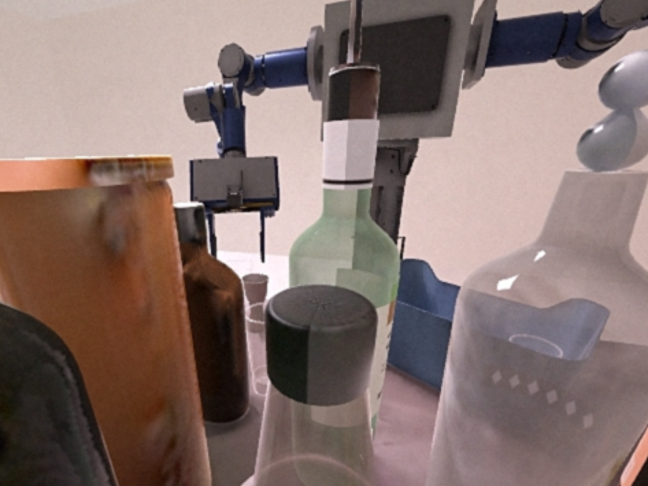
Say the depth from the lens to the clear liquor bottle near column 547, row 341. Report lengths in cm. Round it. 14cm
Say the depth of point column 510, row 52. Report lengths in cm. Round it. 75cm
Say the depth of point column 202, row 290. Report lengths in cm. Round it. 25cm
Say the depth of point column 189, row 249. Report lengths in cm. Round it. 26cm
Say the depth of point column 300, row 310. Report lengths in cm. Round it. 7cm
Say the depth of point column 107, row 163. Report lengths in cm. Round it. 12cm
